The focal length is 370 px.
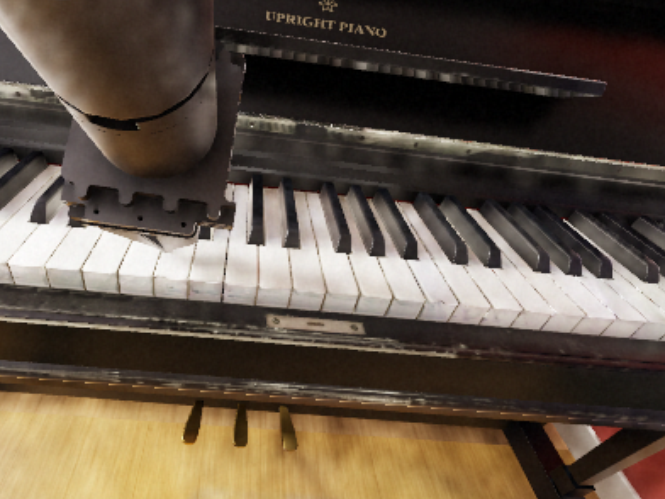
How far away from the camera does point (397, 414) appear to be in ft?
3.210

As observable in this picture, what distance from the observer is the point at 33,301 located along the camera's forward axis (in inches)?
8.00

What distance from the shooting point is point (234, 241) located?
277 mm

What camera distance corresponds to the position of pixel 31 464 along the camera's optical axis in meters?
0.682

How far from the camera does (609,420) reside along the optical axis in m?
0.350

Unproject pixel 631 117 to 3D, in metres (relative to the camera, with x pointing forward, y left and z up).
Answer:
(0.429, -0.274, 0.127)

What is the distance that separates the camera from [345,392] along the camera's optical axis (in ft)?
0.940

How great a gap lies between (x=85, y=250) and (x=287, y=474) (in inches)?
32.08

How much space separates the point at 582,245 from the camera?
378 mm

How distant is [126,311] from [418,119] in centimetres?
29.8

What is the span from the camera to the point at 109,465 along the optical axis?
28.94 inches

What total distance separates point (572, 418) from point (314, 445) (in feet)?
2.366

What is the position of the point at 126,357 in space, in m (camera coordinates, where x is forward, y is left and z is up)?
(0.233, 0.144, -0.075)

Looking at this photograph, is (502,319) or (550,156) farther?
(550,156)

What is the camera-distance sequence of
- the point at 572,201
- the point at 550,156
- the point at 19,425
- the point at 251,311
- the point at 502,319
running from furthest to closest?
1. the point at 19,425
2. the point at 572,201
3. the point at 550,156
4. the point at 502,319
5. the point at 251,311

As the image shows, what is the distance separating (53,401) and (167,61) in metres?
1.039

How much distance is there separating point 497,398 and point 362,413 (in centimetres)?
70.0

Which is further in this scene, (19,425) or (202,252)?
(19,425)

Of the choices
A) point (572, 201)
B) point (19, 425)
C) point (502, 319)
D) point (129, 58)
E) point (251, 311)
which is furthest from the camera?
point (19, 425)

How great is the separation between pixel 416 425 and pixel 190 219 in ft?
3.460

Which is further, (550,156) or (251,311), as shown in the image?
(550,156)

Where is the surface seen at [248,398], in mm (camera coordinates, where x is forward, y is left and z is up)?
(282, 69, -115)

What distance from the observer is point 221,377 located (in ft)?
0.858
